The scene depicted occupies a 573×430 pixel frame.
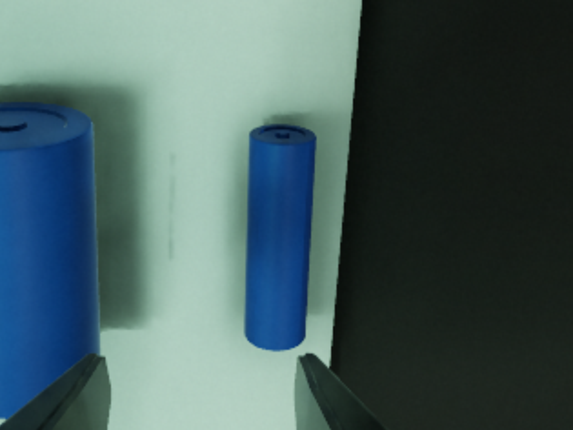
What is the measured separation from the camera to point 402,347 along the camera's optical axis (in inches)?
8.03

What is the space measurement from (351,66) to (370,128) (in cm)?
1.9

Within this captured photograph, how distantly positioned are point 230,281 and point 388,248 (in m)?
0.040

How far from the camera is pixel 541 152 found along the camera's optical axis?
0.185m

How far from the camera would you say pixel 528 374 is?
211mm

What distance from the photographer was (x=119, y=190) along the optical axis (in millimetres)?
170

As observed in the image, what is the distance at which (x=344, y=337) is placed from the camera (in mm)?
201

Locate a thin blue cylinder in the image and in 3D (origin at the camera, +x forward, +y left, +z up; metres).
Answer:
(290, 170), at (0.157, -0.001, 0.009)

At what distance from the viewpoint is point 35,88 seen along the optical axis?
0.159m

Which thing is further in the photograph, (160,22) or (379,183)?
(379,183)

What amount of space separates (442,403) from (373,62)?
3.79 inches

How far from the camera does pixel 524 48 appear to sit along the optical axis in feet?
0.573

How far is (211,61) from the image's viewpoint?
0.161m

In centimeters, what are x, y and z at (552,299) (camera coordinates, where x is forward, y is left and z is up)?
(20.2, -6.7, -2.1)

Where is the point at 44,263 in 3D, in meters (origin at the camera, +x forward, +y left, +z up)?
(0.142, 0.046, -0.009)
